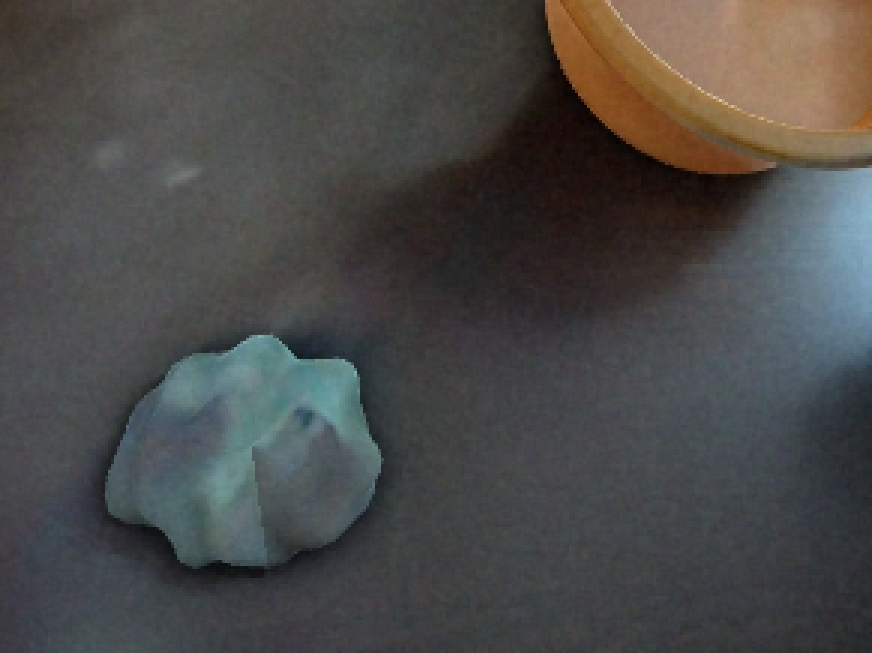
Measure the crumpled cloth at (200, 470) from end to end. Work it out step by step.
Physical span ≈ 13.5 cm
Edges: (105, 501), (365, 419)
Span in pixels = √((365 − 105)² + (501 − 419)²) = 273 px
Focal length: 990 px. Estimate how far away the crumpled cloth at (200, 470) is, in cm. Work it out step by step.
Depth = focal length × physical span / span in pixels = 990 × 13.5 / 273 = 49.0 cm
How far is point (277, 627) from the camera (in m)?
0.504
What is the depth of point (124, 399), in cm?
51.1
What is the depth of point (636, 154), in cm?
62.4
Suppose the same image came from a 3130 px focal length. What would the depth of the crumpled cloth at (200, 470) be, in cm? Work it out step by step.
Depth = focal length × physical span / span in pixels = 3130 × 13.5 / 273 = 154.8 cm
